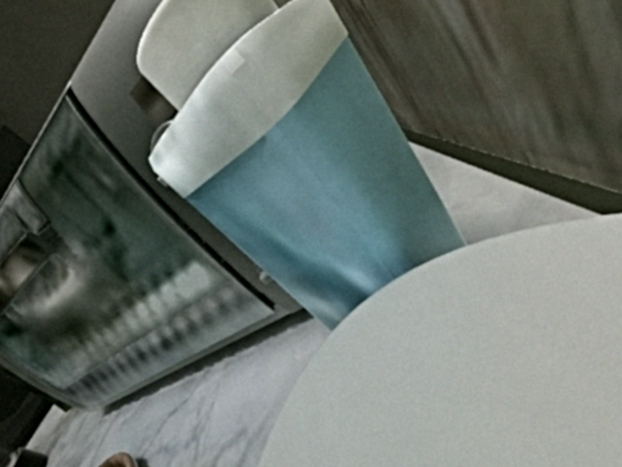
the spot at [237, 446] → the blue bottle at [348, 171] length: 0.19m.
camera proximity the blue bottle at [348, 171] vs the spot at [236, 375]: The blue bottle at [348, 171].
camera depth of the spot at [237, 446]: 0.17m.
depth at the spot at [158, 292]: 0.19m.
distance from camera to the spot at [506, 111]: 0.17m.
